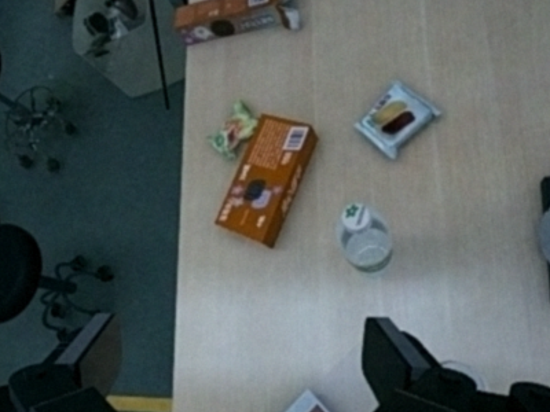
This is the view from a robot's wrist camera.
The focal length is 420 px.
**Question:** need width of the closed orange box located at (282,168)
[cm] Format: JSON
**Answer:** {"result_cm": 10.5}

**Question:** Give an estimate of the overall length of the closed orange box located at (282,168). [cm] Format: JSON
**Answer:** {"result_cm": 21.0}

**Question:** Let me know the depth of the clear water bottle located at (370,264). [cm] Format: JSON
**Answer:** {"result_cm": 54.1}

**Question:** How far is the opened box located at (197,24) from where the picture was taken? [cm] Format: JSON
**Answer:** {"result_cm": 82.3}

